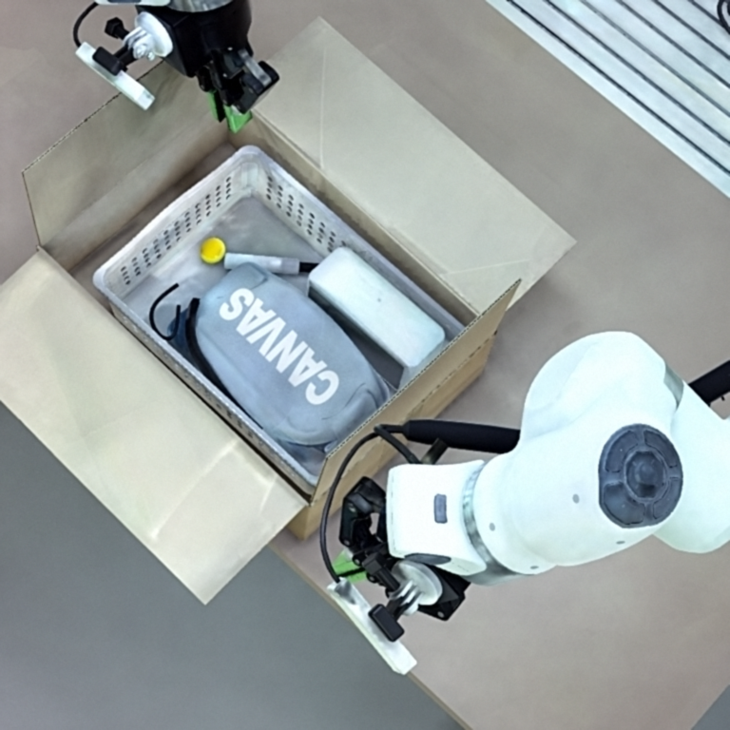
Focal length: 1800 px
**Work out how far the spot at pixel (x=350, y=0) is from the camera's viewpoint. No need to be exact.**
The camera sees the spot at pixel (x=350, y=0) at a depth of 1.9 metres.

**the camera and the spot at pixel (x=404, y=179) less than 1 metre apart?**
No.

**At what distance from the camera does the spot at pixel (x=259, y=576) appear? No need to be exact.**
From the viewpoint of this photo, the spot at pixel (x=259, y=576) is 2.6 metres away.

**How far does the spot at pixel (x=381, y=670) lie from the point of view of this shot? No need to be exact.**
The spot at pixel (x=381, y=670) is at a depth of 2.5 metres.

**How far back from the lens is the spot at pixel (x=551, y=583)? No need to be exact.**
Measured from the camera, the spot at pixel (x=551, y=583) is 1.6 metres away.

